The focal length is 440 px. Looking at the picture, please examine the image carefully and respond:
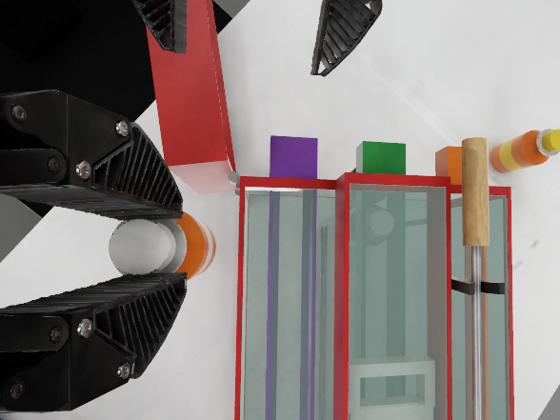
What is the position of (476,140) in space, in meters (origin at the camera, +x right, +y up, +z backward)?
(0.144, 0.051, -0.306)

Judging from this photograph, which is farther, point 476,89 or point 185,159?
point 476,89

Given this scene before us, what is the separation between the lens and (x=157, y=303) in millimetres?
171

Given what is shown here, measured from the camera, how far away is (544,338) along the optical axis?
521 mm

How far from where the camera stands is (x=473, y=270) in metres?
0.306

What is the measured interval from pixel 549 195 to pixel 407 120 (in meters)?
0.217

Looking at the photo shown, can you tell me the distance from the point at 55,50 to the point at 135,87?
0.523 feet

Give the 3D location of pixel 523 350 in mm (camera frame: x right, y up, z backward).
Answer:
(310, -179, -518)

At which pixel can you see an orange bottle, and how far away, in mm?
(526,146), 459 mm

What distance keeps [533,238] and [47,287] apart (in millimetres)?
565

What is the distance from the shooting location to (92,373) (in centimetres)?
13.4

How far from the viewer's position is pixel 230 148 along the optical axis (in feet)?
1.616

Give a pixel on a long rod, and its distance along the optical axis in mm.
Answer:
[479, 189], 304 mm

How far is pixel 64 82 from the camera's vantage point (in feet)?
3.235

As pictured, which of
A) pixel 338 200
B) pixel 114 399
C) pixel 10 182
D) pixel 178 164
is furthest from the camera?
pixel 114 399

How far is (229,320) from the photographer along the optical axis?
0.509 meters

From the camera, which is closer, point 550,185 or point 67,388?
point 67,388

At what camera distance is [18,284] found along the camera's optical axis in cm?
50.4

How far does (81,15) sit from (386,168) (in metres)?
0.865
